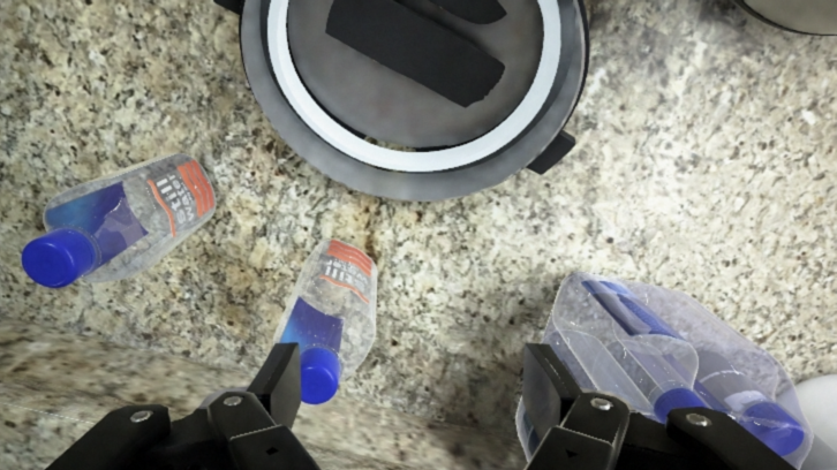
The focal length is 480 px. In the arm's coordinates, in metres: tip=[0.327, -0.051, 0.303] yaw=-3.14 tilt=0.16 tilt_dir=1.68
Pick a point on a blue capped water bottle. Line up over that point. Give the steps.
Blue capped water bottle: pixel (345, 327)
Spot straight below the gripper: (395, 190)
Error right in the picture ~ -0.035 m
Error up in the picture ~ -0.064 m
Picture right, in the arm's axes = (cos(yaw), sin(yaw)) = (cos(-3.14), sin(-3.14)) = (-1.000, -0.002)
Picture up, in the arm's axes = (-sin(yaw), cos(yaw)) = (0.002, -1.000)
Move = error right * picture right + error up * picture up = -0.035 * (-1.000, -0.002) + (-0.064) * (0.002, -1.000) = (0.035, 0.064) m
New position = tip + move = (0.327, -0.051) + (0.035, 0.064) = (0.362, 0.013) m
Distance to move = sqrt(0.035**2 + 0.064**2) = 0.073 m
Lined up before the move (within 0.02 m)? 0.073 >= 0.02, so no
